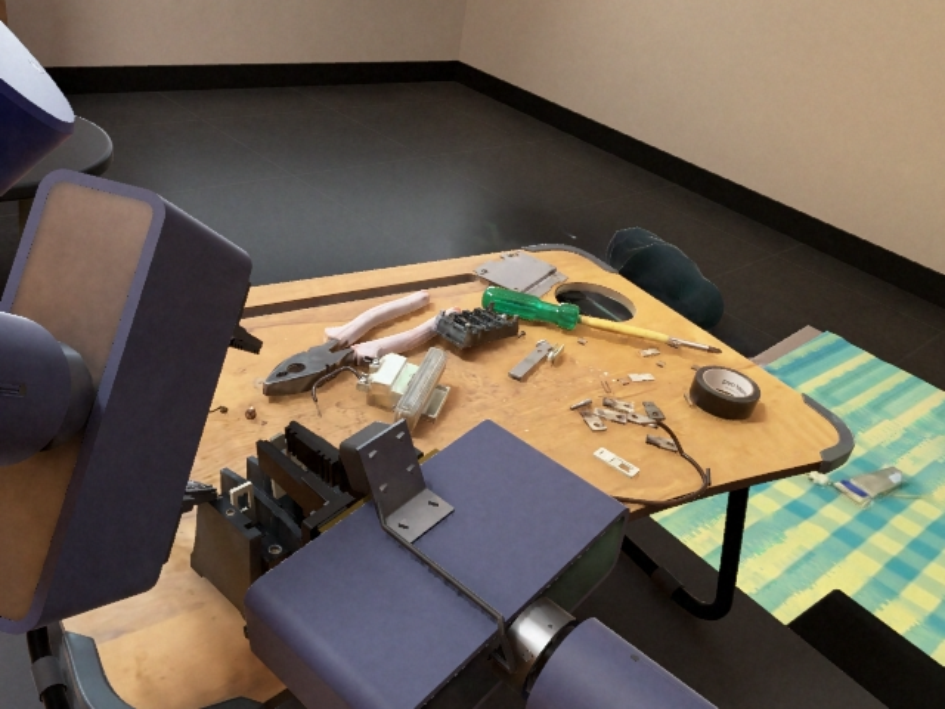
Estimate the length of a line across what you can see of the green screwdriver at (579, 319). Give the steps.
Physical size: about 22.1 cm
Edges: (481, 297), (721, 352)
Size in pixels = sqrt((721 - 481)^2 + (352 - 297)^2) = 246 px
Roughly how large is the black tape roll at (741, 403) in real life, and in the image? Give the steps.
Physical size: about 5.3 cm
Edges: (692, 382), (757, 403)
Size in pixels = sqrt((757 - 692)^2 + (403 - 382)^2) = 68 px
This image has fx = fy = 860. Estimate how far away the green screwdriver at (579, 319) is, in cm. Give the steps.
Depth = focal length * physical size / size in pixels = 860 * 22.1 / 246 = 77.3 cm
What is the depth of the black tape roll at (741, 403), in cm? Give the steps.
Depth = focal length * physical size / size in pixels = 860 * 5.3 / 68 = 67.0 cm
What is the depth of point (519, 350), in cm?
73.4
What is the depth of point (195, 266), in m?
0.314
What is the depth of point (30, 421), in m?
0.242
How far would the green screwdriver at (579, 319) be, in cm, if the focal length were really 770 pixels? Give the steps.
Depth = focal length * physical size / size in pixels = 770 * 22.1 / 246 = 69.2 cm
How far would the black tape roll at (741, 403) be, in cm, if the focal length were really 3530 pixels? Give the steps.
Depth = focal length * physical size / size in pixels = 3530 * 5.3 / 68 = 275.1 cm
